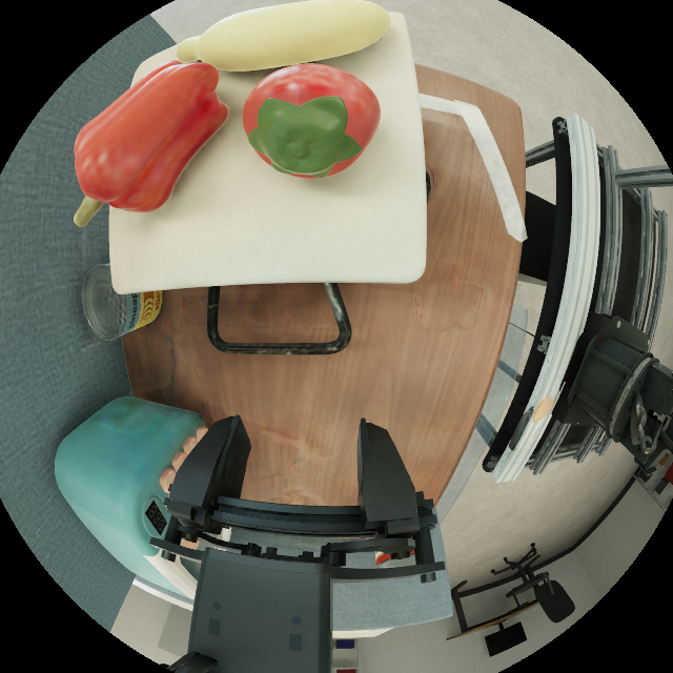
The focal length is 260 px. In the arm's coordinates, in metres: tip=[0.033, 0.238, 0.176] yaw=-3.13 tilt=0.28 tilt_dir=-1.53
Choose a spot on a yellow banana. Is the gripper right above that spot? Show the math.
Yellow banana: at (245, 59)
Spot straight below the gripper: (318, 348)
Error right in the picture ≈ -0.018 m
Error up in the picture ≈ 0.154 m
Picture right, in the arm's axes = (cos(yaw), sin(yaw)) = (cos(-3.13), sin(-3.13)) = (-1.000, -0.012)
Picture up, in the arm's axes = (-sin(yaw), cos(yaw)) = (0.012, -1.000)
Move = error right · picture right + error up · picture up = -0.018 · (-1.000, -0.012) + 0.154 · (0.012, -1.000) = (0.020, -0.154) m
Goal = tip + move = (0.033, 0.238) + (0.020, -0.154) = (0.053, 0.084) m
Distance to move = √(0.020² + (-0.154)²) = 0.155 m
Lined up (within 0.02 m)? 0.155 ≥ 0.02, so no
